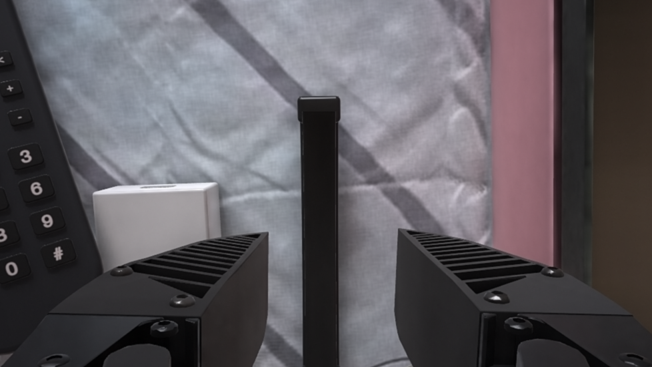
**Question:** What is the true 3D distance from the surface at (187, 275) to the black strip located at (319, 211)? Answer in a sentence.
**Answer:** They're about 3.3in apart.

**Question:** What is the true 3D distance from the surface at (609, 213) to the surface at (111, 305)? Answer in a sentence.
**Answer:** They're about 6.7in apart.

**Question:** What is the true 3D distance from the surface at (621, 246) to the surface at (303, 294)? Answer in a sentence.
**Answer:** They're about 4.6in apart.

**Question:** What distance separates the black strip located at (319, 211) from the camera? Tell me briefly.
**Answer:** About 6.8in from the camera.

**Question:** Tell me how far into the scene the surface at (609, 213) sits, measured from the camera. Tell me briefly.
**Answer:** Somewhere near 7.1in.

**Question:** For this image, determine the depth of the surface at (187, 275). Answer in a sentence.
**Answer:** It's roughly 3.7in from the lens.

**Question:** Estimate the distance between the camera and the surface at (621, 246). Answer in a sentence.
**Answer:** It's about 7.2in away.

**Question:** Find the depth of the surface at (303, 294). Answer in a sentence.
**Answer:** I'd say 7.2in.

